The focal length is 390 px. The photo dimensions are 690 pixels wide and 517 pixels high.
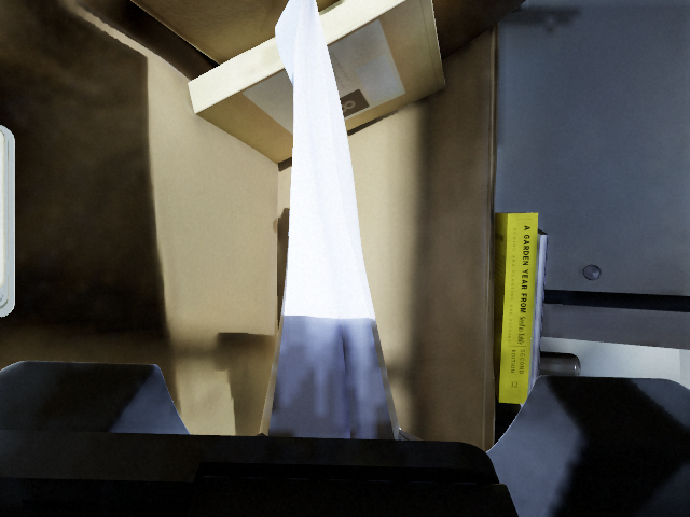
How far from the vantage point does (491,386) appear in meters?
0.41

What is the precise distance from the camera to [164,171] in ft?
1.01

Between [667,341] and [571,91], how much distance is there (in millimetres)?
984

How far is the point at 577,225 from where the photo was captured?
4.895 ft

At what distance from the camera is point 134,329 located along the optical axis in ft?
0.88

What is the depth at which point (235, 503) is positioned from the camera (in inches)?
1.37

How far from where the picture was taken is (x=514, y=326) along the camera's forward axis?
1.376 feet

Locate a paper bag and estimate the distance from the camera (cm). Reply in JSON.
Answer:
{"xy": [320, 346], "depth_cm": 13.8}

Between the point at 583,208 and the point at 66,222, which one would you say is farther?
the point at 583,208

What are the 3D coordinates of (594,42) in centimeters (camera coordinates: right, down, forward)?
(96.1, -83.2, 151.3)

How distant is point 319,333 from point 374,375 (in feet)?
0.08

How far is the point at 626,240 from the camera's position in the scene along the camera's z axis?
4.671 ft

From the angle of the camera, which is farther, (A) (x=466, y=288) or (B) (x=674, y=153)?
(B) (x=674, y=153)

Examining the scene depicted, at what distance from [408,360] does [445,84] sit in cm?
32.1

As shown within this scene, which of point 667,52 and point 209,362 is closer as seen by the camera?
point 209,362

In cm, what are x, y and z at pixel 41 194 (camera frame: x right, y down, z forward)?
(-17.3, -3.7, 22.4)

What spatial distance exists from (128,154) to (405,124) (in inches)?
12.23

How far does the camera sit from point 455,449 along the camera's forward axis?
0.128ft
